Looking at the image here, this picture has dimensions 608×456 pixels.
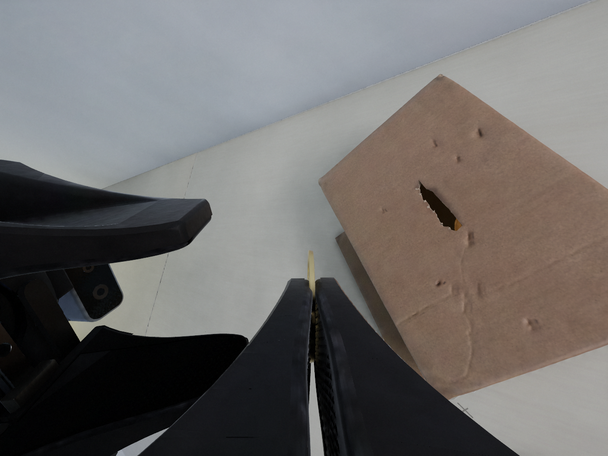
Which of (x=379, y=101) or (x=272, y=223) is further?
(x=272, y=223)

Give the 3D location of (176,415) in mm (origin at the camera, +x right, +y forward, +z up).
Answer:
(-37, 76, -55)

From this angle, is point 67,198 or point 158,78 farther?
point 158,78

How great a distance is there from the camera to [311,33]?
32.0 cm

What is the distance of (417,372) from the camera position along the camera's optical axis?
24.7 cm

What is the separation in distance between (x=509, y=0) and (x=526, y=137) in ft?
0.67

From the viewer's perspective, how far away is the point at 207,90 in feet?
1.49

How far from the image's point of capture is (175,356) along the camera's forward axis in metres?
0.09

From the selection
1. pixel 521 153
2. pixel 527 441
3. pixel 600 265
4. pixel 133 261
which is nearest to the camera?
pixel 600 265

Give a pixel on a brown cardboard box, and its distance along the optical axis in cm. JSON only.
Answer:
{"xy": [528, 268], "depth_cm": 14.1}

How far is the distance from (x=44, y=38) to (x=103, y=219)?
565 mm

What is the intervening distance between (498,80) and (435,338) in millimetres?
285

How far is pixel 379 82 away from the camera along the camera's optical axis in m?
0.38

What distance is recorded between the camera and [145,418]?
7.4 cm

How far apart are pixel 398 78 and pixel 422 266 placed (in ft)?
0.99

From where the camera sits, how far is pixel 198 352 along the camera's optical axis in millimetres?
92

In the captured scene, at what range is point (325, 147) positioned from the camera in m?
0.41

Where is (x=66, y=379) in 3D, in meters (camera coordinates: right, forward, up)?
(-0.082, 0.090, -0.052)
